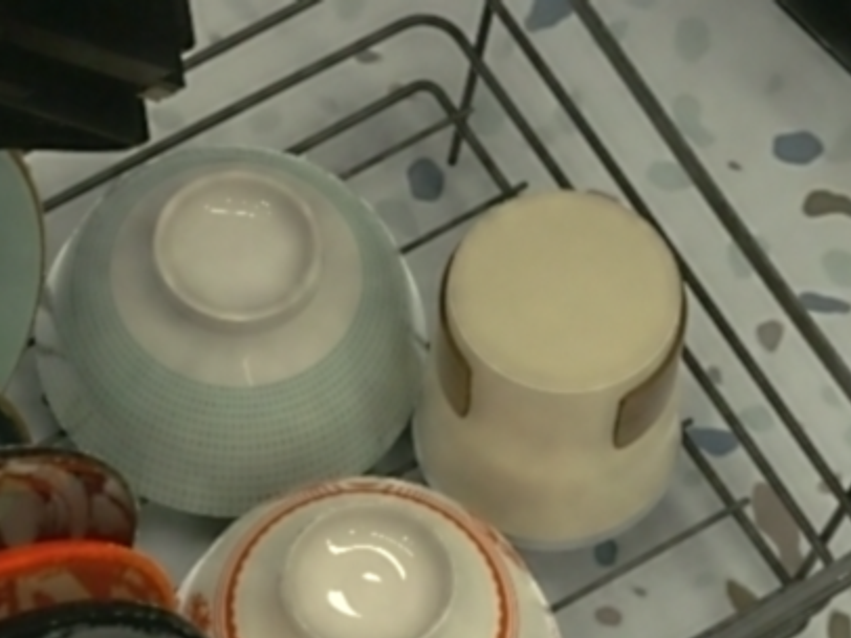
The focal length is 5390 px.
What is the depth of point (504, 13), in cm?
155.2
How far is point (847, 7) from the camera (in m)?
1.64
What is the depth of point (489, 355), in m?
1.47
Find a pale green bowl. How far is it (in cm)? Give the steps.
Location: (198, 311)
Endpoints: (46, 391), (406, 266)
Apparent size = √((406 - 46)² + (391 - 266)²) = 381 px
Real size ≈ 10.9 cm
Depth = focal length · real size / apparent size = 5390 · 10.9 / 381 = 154.2 cm
